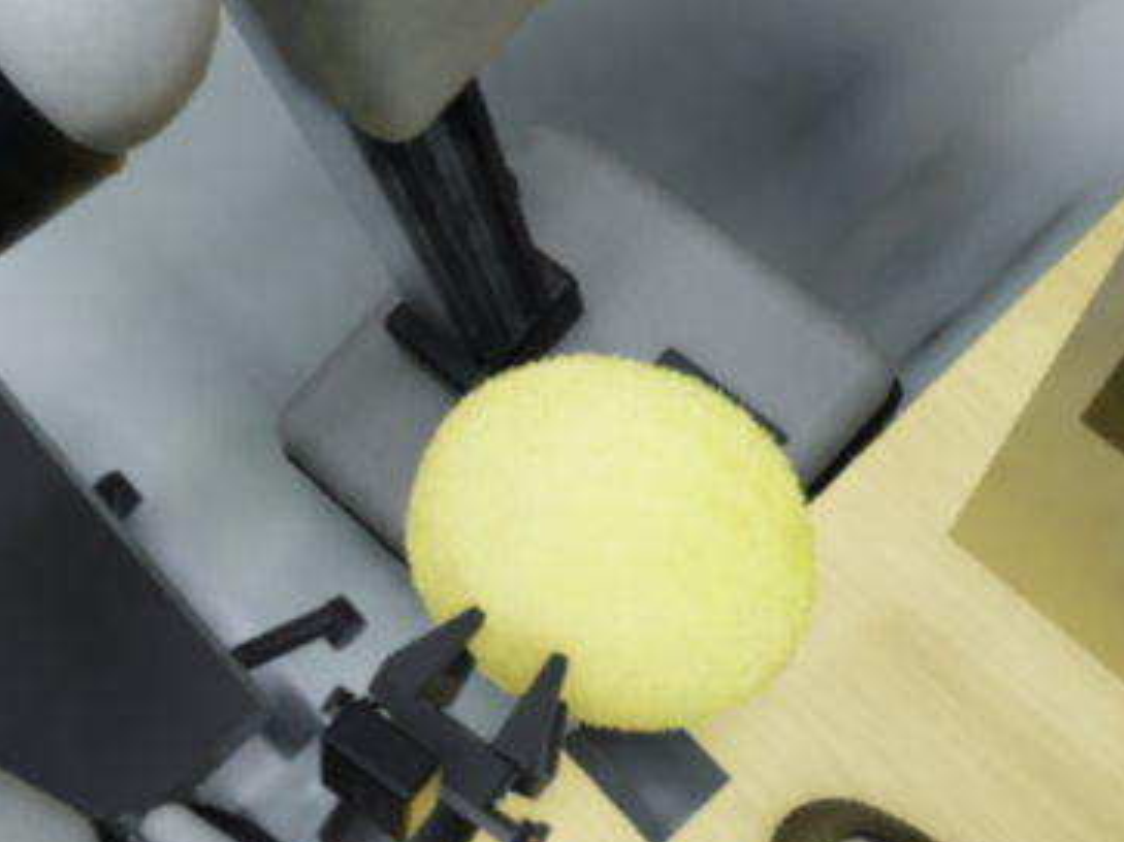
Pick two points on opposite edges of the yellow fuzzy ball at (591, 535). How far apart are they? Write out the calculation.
Real size ≈ 17.9 cm
Edges: (415, 476), (810, 608)
Size in pixels = √((810 - 415)² + (608 - 476)²) = 416 px
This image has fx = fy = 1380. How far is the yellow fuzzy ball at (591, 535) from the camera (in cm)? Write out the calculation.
Depth = focal length × real size / size in pixels = 1380 × 17.9 / 416 = 59.4 cm
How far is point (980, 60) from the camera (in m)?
1.588
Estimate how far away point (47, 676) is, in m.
1.170
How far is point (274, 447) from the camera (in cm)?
167.3
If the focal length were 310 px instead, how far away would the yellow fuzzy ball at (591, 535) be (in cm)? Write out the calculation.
Depth = focal length × real size / size in pixels = 310 × 17.9 / 416 = 13.3 cm
